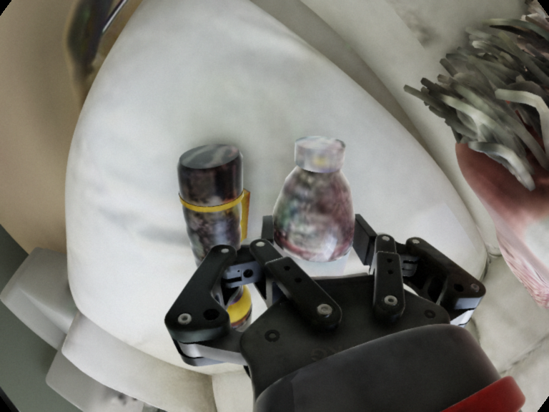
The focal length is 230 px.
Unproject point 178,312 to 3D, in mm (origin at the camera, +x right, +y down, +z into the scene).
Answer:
(-35, 39, 73)

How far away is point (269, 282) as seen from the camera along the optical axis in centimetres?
10.0

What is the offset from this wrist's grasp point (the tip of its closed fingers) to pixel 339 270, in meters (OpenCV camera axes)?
(0.019, 0.032, -0.013)

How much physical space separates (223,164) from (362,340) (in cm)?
12.7

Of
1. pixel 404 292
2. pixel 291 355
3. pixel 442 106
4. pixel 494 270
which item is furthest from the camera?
pixel 494 270

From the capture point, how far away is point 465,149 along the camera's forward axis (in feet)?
0.307

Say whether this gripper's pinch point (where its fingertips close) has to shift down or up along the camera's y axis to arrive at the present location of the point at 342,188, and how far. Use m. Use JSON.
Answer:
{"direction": "up", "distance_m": 0.025}

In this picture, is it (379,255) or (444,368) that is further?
(379,255)

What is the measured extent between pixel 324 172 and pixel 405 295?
0.249ft

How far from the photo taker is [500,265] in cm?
27.1

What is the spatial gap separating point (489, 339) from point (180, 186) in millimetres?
513

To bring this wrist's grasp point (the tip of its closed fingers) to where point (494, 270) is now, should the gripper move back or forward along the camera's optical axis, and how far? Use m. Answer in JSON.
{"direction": "forward", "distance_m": 0.109}

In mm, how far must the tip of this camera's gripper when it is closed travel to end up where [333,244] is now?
38

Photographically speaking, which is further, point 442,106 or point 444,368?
point 442,106

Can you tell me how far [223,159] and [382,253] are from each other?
116 millimetres

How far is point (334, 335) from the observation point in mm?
67

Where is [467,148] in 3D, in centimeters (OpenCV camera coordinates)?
(10.6, -3.2, 9.2)

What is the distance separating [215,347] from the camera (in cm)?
6.8

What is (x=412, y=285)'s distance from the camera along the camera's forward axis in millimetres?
114

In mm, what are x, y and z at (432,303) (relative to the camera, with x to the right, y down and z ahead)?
(65, 40, 74)

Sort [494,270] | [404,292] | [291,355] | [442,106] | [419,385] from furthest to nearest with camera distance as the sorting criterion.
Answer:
[494,270]
[442,106]
[404,292]
[291,355]
[419,385]

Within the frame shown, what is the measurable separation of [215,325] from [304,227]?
0.260ft

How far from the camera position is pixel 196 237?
165mm

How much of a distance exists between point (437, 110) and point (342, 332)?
0.460ft

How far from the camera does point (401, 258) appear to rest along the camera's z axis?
0.383ft

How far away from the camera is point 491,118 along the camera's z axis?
0.064 metres

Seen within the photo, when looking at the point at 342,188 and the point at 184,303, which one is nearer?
the point at 184,303
